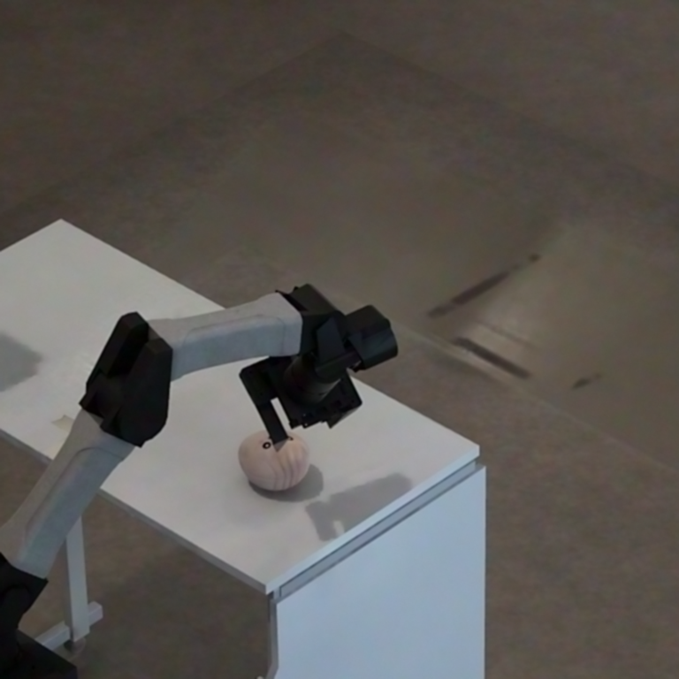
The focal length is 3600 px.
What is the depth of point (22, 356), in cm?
482.2
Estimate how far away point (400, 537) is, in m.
4.58
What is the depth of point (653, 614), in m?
5.54
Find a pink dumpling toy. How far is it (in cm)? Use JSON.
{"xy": [262, 462], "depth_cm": 453.4}
